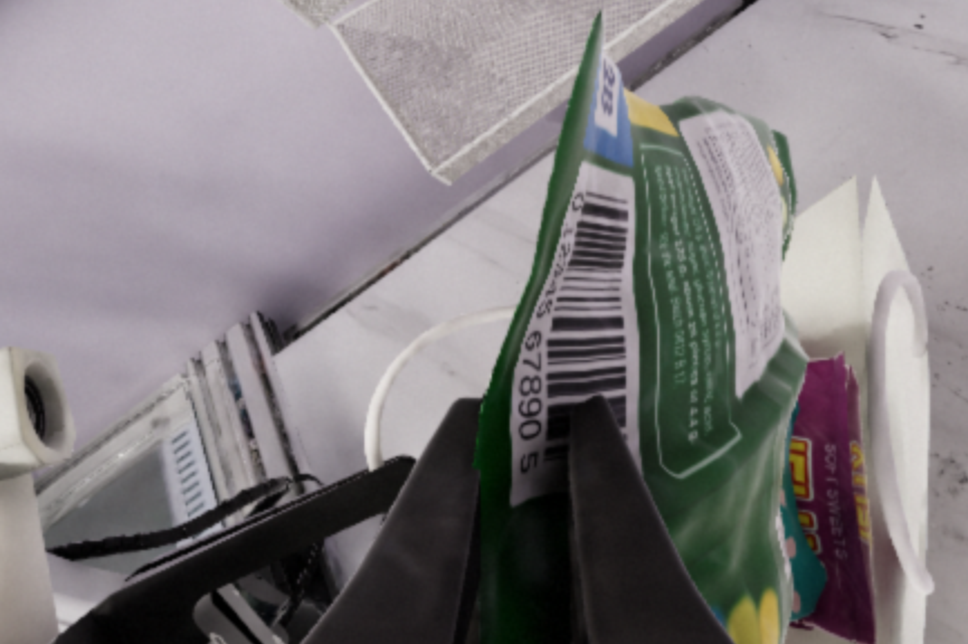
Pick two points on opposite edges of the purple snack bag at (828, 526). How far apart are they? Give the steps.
Real span ≈ 12.5 cm
Endpoints: (819, 358), (834, 636)
Span in the image = √((834 − 819)² + (636 − 358)²) = 278 px
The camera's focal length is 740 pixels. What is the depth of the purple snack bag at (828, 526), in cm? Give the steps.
Depth = focal length × real span ÷ span in the image = 740 × 12.5 ÷ 278 = 33.3 cm
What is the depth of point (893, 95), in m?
0.60
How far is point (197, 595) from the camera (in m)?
0.17
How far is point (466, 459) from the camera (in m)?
0.08
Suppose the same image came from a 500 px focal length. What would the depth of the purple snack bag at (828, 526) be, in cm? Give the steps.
Depth = focal length × real span ÷ span in the image = 500 × 12.5 ÷ 278 = 22.5 cm
